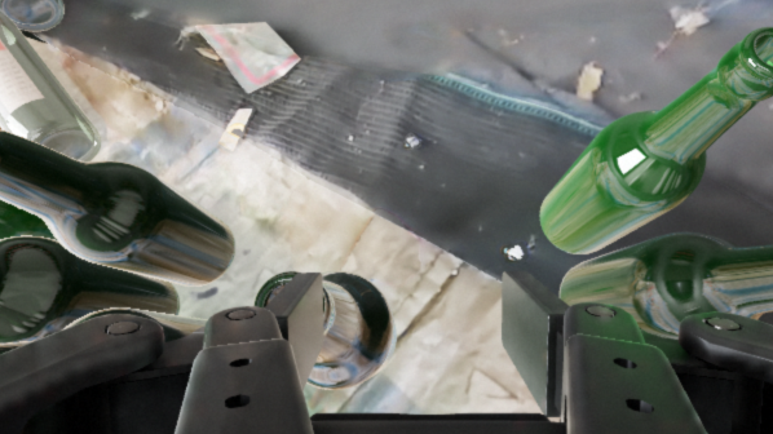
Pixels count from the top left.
The jaws are nearer to one of the spot at pixel column 266, row 69 and the green glass bottle located at column 107, row 212, namely the green glass bottle located at column 107, row 212.
The forward distance from the fingertips along the gripper's axis to the spot at pixel column 248, row 56 is 14.9 inches.
Pointing the TCP at the spot at pixel column 248, row 56 means moving it in the image up.
The lateral correction needed for the spot at pixel column 248, row 56 is to the left.
